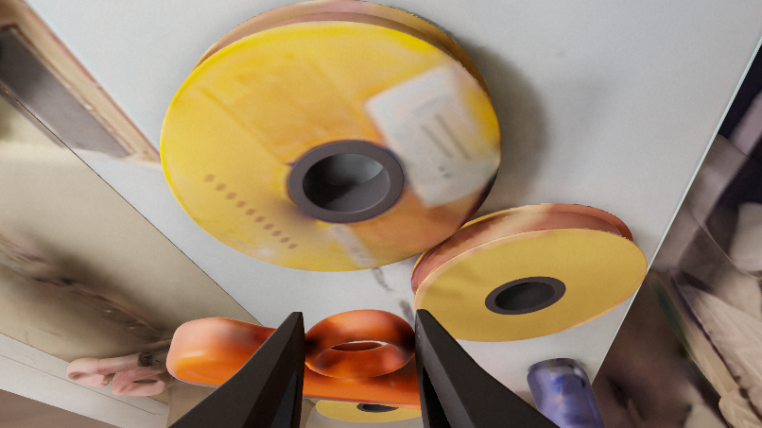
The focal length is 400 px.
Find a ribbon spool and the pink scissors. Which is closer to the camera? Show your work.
Ribbon spool: pixel (567, 256), depth ≈ 19.0 cm
Pink scissors: pixel (83, 368), depth ≈ 31.1 cm
Comparison: 19.0 < 31.1
Closer: ribbon spool
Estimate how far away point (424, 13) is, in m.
0.12
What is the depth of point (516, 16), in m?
0.12
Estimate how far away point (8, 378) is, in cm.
35.3
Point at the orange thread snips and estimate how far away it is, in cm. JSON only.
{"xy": [359, 363], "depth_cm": 12.6}
